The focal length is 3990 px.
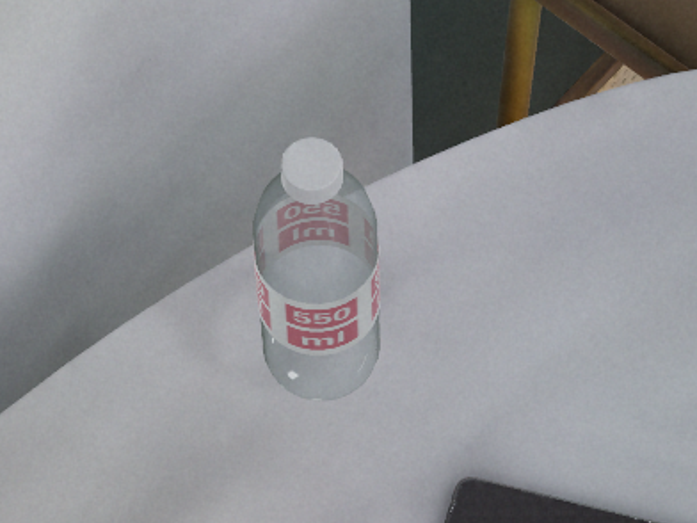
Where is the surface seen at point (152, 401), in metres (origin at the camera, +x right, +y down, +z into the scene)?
(-0.103, 0.073, 2.097)

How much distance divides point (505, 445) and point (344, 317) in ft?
0.441

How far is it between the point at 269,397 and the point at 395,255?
0.106 m

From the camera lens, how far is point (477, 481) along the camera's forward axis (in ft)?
6.770

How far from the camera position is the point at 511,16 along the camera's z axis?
265.4cm

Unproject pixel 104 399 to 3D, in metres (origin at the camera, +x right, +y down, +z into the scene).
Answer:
(-0.128, 0.072, 2.098)

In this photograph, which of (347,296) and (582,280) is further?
(582,280)

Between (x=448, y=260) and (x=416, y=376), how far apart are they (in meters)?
0.070

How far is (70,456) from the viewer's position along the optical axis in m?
2.084

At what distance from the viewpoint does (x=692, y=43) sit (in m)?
2.547

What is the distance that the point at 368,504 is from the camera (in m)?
2.069

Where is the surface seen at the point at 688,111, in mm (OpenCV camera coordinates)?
(185, -82, 2169)

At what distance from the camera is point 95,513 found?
2069 mm

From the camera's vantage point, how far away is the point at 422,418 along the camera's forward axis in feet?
6.857

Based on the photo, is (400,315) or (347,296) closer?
(347,296)

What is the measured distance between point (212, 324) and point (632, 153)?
247mm

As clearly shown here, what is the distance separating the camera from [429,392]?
2.097 metres

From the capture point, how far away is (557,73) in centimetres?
305.5

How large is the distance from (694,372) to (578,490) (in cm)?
9.1
